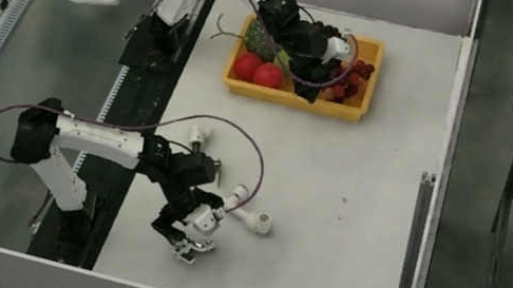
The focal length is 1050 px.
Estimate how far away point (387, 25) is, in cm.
284.0
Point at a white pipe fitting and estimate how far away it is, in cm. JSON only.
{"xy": [258, 223], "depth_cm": 238.0}
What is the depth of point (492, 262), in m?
3.174
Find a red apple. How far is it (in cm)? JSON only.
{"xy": [245, 73], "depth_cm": 264.2}
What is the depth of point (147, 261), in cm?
236.3
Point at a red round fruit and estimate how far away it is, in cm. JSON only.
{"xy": [262, 78], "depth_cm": 260.8}
